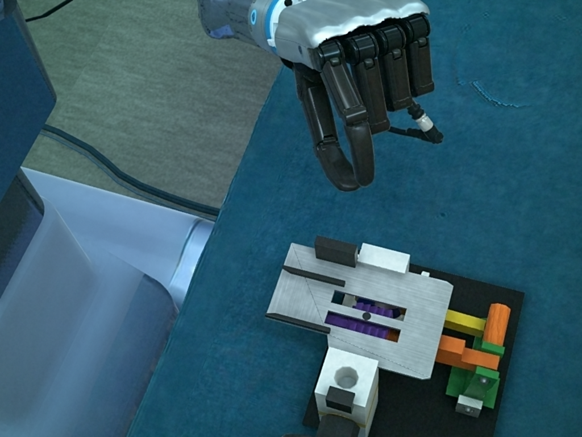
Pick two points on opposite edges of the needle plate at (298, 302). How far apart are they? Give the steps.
Actual size: about 13.9 cm
Opposite edges: (281, 271), (440, 336)
Size in the image = sqrt((440 - 281)^2 + (336 - 271)^2) = 172 px
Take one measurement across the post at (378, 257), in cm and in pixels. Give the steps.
Actual size: about 4.2 cm
Opposite edges: (359, 252), (409, 265)
Size in the image = sqrt((409 - 359)^2 + (265 - 252)^2) = 52 px
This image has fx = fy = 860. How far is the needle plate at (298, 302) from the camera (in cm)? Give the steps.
Distance from the camera = focal length * actual size / size in the image = 860 * 13.9 / 172 = 69.5 cm
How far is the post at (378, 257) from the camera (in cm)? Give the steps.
Distance from the camera = focal length * actual size / size in the image = 860 * 4.2 / 52 = 69.5 cm
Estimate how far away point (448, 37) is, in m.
0.953
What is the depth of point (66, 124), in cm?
181.3
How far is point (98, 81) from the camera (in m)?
1.862
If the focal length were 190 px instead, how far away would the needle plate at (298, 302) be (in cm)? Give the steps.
Distance from the camera = focal length * actual size / size in the image = 190 * 13.9 / 172 = 15.4 cm
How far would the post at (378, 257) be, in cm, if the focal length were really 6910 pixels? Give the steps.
Distance from the camera = focal length * actual size / size in the image = 6910 * 4.2 / 52 = 558.1 cm
